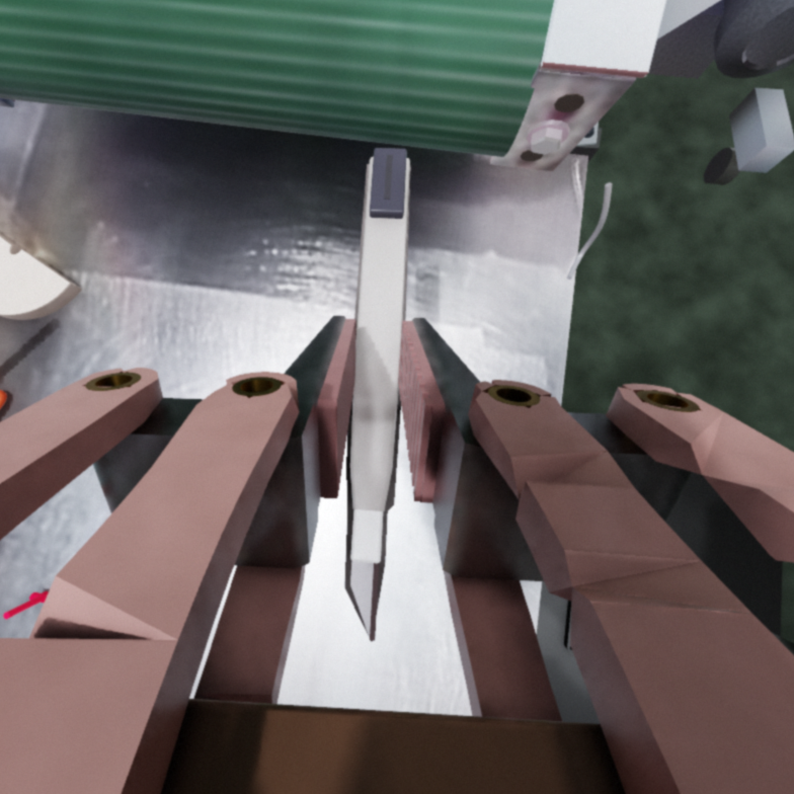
Measured along the approach axis, the fingertips are short of the white half disc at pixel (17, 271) by 14.9 centimetres.
For the TCP to aim directly at the white half disc, the required in-plane correction is 25.3 centimetres left and 0.7 centimetres up.
